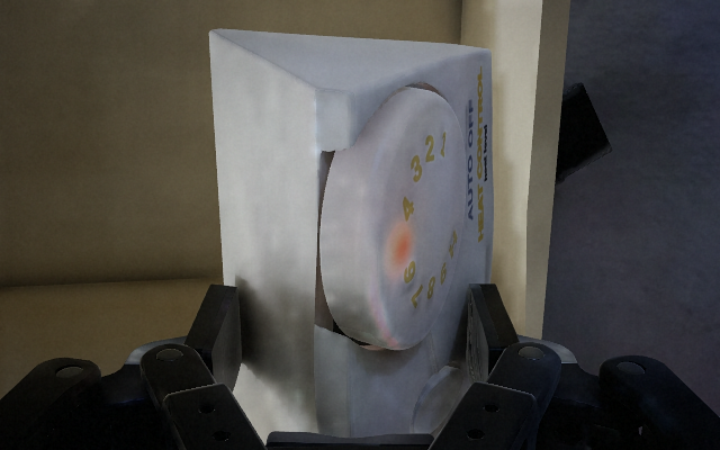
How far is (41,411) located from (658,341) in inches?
40.86

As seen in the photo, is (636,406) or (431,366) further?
(431,366)

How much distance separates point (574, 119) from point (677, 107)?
0.230 meters

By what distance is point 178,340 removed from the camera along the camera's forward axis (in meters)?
0.184

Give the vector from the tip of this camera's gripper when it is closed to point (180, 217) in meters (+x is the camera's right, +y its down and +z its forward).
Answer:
(-0.087, -0.027, 0.184)

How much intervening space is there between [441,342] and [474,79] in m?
0.064

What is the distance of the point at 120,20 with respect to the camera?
36.7 cm

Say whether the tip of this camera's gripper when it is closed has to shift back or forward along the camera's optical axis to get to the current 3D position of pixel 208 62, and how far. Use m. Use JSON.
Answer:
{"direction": "forward", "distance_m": 0.162}

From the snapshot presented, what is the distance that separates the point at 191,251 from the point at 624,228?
2.392ft

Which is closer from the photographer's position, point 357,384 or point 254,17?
point 357,384

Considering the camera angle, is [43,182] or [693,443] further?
[43,182]

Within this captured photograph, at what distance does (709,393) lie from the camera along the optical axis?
1113mm

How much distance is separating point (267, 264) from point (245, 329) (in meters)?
0.033

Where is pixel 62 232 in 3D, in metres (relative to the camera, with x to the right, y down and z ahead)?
(-0.145, 0.004, 0.395)

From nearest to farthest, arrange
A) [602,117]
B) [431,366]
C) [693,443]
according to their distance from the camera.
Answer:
[693,443] < [431,366] < [602,117]

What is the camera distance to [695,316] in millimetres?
1067

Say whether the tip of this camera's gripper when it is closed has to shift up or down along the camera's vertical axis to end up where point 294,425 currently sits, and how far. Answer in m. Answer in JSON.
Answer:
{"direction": "down", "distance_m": 0.022}

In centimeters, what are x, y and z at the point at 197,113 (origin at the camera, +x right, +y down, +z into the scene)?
(-7.7, -5.3, 38.5)

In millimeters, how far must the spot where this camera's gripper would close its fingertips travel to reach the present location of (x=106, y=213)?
218

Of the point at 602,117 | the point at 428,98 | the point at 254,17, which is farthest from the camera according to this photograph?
the point at 602,117

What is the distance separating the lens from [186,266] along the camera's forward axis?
409mm

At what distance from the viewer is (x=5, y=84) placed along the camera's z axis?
370 millimetres

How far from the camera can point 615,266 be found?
3.358 feet

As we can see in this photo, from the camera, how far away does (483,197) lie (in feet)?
0.689

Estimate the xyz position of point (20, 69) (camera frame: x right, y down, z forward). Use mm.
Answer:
(-154, -71, 368)

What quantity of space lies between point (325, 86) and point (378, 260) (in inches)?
1.33

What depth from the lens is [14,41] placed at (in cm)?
36.4
